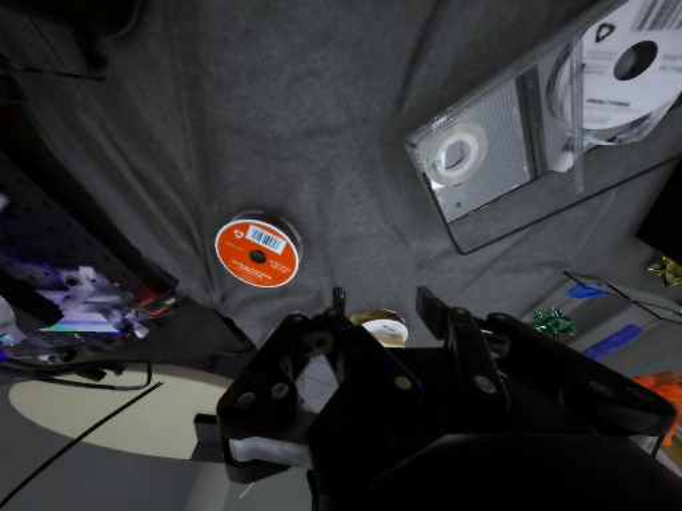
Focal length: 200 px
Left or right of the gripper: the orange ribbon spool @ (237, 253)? left
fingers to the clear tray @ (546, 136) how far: about 20.7cm
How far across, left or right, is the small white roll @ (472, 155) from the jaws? 9.0cm to the right
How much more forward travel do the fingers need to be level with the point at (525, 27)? about 3.7cm
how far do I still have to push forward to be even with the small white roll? about 4.8cm
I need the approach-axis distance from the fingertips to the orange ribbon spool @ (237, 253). about 8.8cm
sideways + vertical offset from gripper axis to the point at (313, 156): 5.8cm to the left; 12.1cm up
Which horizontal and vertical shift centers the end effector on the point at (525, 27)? 11.1cm to the right; 20.6cm up
